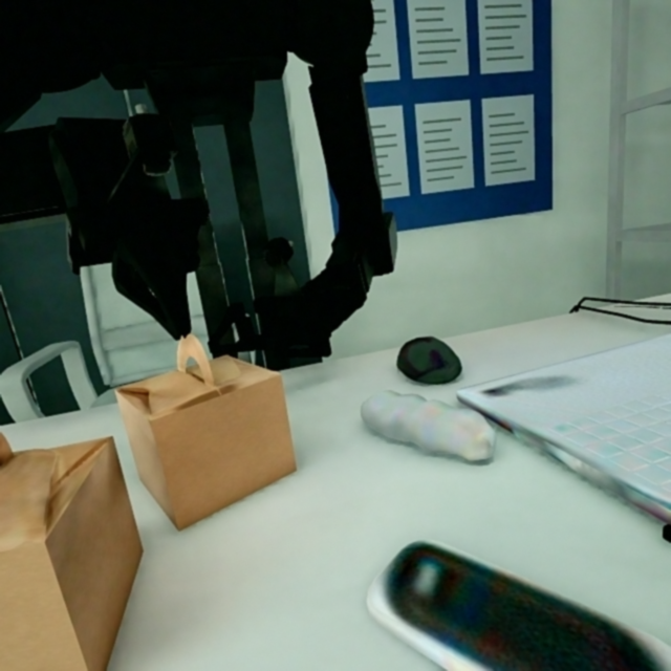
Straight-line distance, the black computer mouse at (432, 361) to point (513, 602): 30.9 cm.
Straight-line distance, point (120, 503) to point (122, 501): 0.4 cm.
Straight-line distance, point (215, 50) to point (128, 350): 120.7 cm.
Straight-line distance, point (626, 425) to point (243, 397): 28.2 cm.
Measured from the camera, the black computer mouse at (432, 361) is 49.5 cm away.
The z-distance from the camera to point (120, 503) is 26.0 cm.
